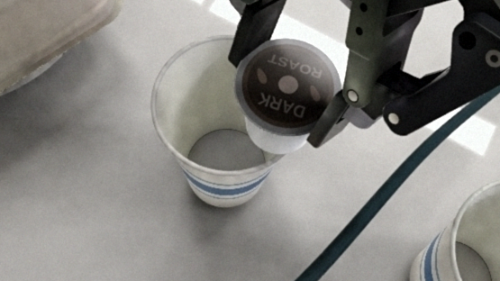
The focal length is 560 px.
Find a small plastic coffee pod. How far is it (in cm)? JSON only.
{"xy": [284, 122], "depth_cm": 25.2}
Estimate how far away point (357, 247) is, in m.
0.415
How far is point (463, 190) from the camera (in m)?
0.435
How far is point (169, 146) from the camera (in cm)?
30.6
